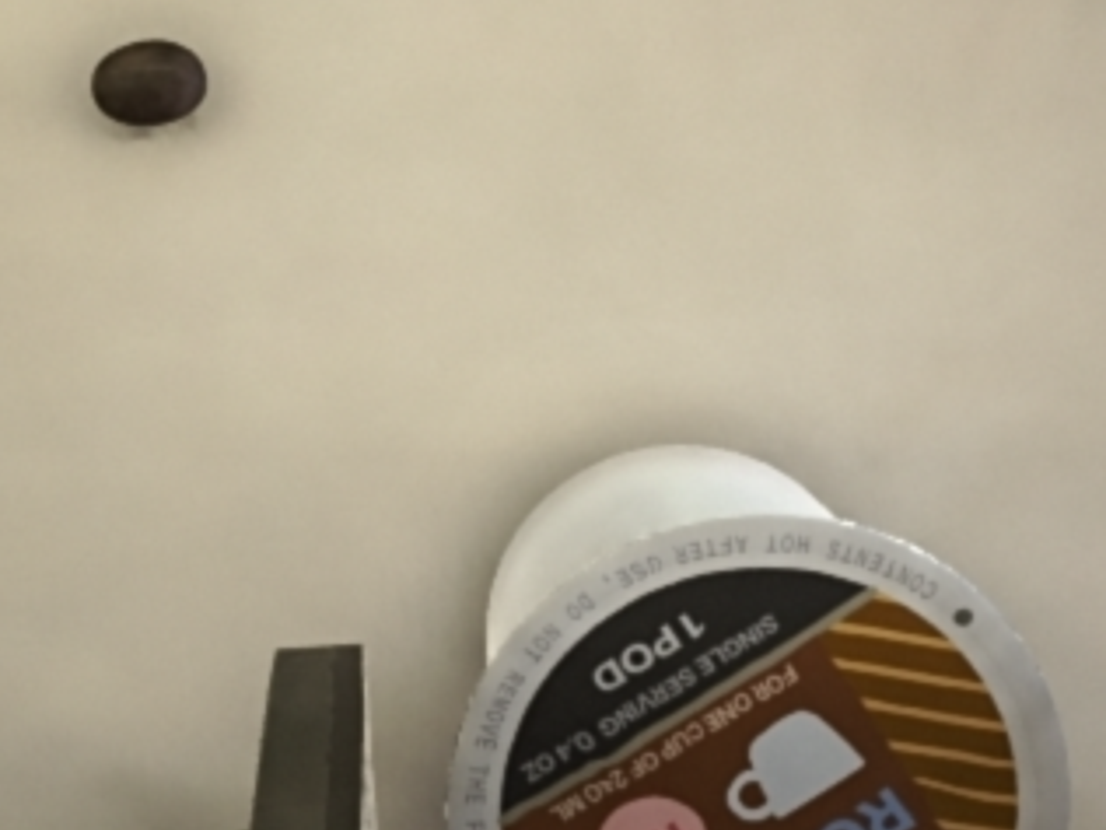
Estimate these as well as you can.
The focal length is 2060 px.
Operator: How far into the scene is the bean located at (148, 82), counting from the camera, in meters? Return JSON.
Robot: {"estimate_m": 0.197}
Operator: Would you mind estimating how wide the bean located at (148, 82) is, in meters? Return JSON.
Robot: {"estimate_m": 0.011}
